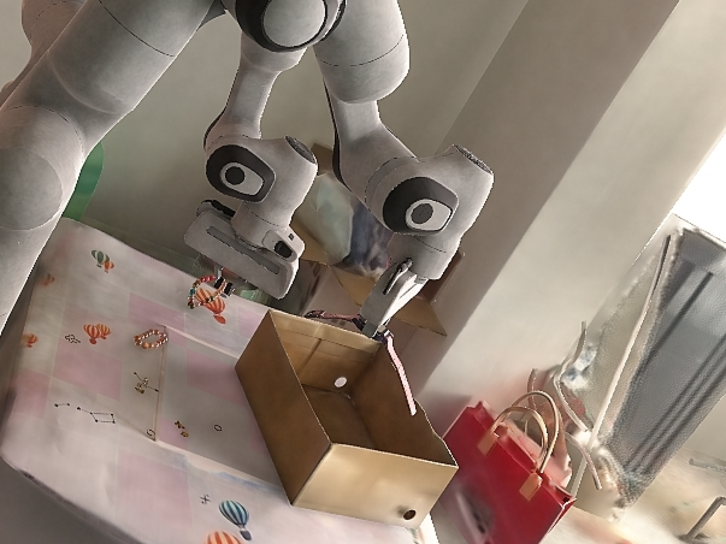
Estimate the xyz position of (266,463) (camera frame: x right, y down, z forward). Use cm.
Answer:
(-14.0, 27.8, 161.4)

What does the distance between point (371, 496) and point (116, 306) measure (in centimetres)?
51.0

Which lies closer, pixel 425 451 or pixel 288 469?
pixel 288 469

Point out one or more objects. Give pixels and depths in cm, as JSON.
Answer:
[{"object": "brown cardboard box", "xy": [405, 476], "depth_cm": 160.7}]

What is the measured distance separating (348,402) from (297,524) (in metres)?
0.393

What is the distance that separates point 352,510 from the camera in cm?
160.7

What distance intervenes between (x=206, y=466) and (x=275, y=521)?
122 mm

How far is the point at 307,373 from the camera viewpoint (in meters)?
1.856

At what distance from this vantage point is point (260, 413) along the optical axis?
5.541 ft

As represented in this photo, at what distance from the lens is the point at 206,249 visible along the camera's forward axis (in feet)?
6.227

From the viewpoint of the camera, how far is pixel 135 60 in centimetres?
115.2

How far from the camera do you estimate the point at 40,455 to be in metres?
1.367

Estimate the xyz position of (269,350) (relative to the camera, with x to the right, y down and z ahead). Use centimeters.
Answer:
(-14.5, 12.1, 171.3)

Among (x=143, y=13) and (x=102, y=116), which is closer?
(x=143, y=13)

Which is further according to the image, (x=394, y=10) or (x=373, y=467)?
(x=373, y=467)

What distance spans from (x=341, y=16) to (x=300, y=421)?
629mm

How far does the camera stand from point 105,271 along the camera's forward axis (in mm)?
1832

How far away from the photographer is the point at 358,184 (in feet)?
4.895
